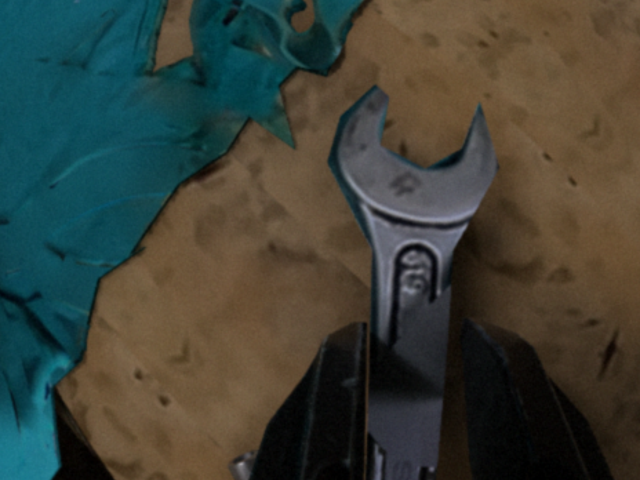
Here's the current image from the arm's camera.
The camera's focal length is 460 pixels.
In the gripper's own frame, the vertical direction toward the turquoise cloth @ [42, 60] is up.
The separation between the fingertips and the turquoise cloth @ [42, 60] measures 18 centimetres.
